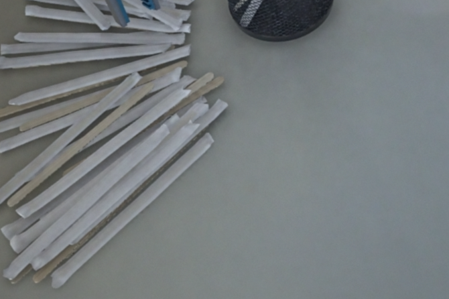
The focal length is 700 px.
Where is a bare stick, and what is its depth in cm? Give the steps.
Location: (18, 195)
Opposite edges: (8, 205), (153, 83)
Apparent size = sqrt((153 - 8)^2 + (205 - 83)^2) = 189 px
True size: about 14.0 cm
Depth = focal length * true size / apparent size = 700 * 14.0 / 189 = 51.9 cm
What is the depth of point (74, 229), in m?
0.480
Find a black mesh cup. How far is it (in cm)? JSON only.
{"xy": [274, 21], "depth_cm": 54.9}
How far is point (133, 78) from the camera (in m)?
0.541
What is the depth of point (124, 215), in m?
0.484
